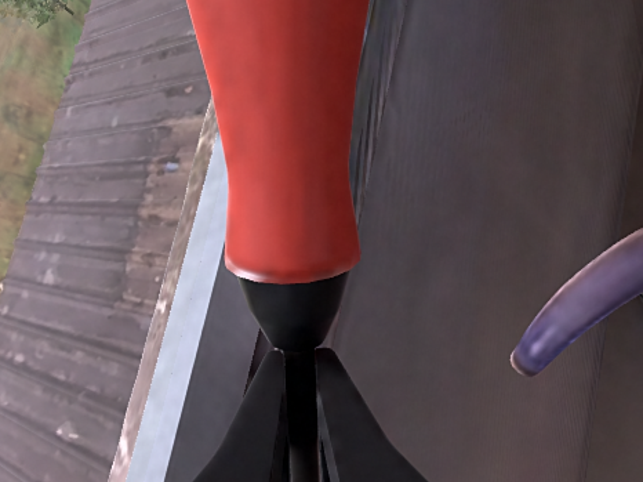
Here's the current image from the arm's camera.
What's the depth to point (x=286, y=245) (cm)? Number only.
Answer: 8.7
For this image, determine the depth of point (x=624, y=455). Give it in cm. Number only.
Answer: 90.2
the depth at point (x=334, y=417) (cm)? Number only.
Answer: 8.2
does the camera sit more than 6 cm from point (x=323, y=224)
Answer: yes
